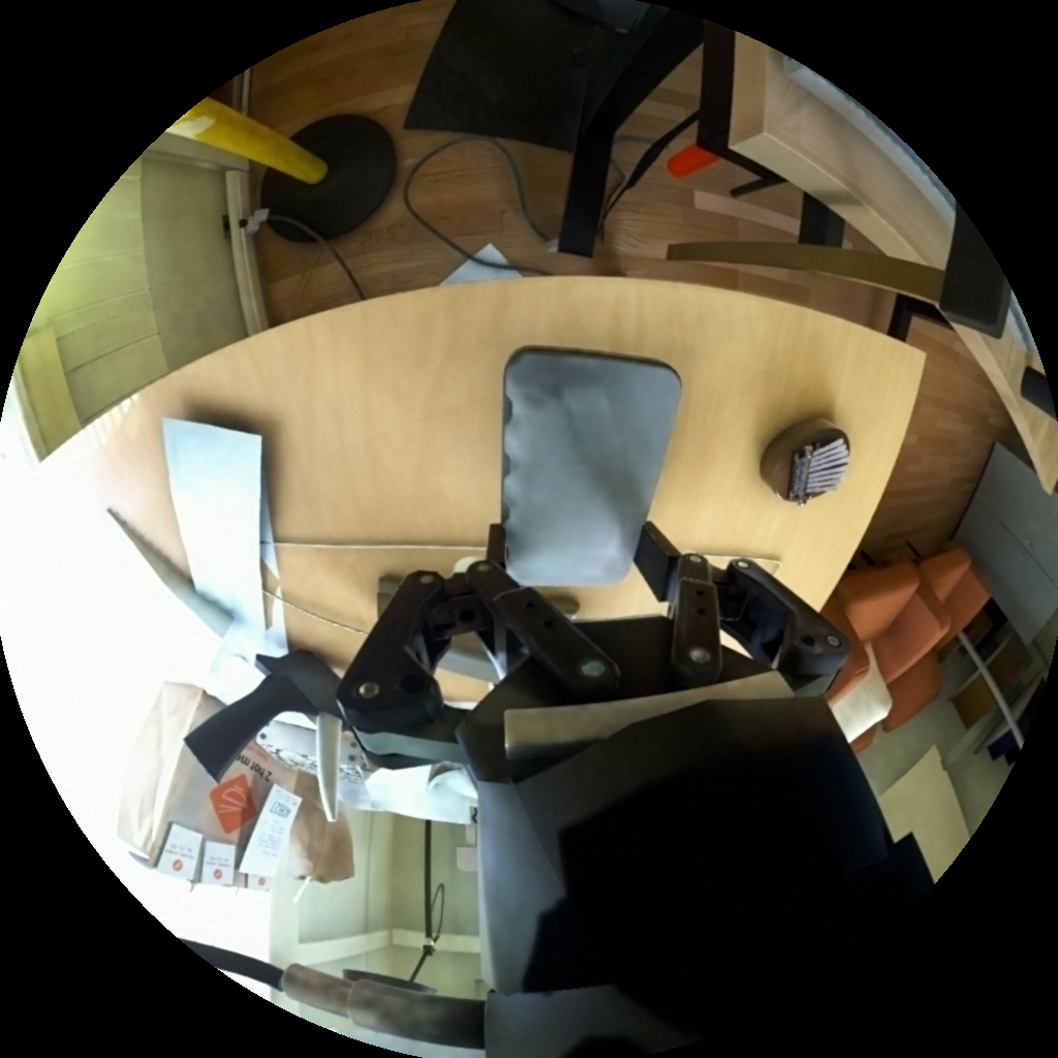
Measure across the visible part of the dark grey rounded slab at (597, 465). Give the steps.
Real span ~ 6.3 cm
Endpoints: (501, 464), (662, 467)
Span in the image = sqrt((662 - 501)**2 + (467 - 464)**2) = 161 px
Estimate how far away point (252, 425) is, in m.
0.16
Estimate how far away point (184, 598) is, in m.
0.21
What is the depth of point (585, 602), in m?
0.26
